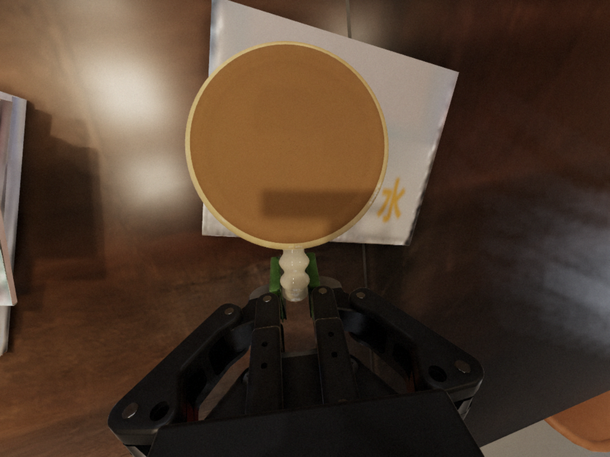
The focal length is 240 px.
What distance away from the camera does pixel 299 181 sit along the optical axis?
0.344 ft

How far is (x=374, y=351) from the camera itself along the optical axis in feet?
0.394

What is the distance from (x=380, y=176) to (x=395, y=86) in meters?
0.246

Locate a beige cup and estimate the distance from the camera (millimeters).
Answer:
[272,132], 102 millimeters

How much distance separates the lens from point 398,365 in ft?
0.355

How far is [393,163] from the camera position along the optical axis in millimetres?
318

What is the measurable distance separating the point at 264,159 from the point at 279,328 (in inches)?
2.95

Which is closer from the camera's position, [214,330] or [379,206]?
[214,330]

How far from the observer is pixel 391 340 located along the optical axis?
0.351 feet

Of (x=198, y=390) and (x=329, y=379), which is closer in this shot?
(x=329, y=379)

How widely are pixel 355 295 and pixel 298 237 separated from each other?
0.144 feet

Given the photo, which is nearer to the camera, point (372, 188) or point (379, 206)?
point (372, 188)

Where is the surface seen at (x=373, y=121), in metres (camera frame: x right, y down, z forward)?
(0.030, -0.046, 0.104)

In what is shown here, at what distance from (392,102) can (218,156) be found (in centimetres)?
27.1

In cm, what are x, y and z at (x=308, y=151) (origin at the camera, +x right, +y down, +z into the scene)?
(0.1, -3.4, 10.4)

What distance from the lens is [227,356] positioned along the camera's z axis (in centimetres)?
12.1

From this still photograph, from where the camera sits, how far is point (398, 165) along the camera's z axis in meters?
0.321

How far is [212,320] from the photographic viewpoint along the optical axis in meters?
0.113
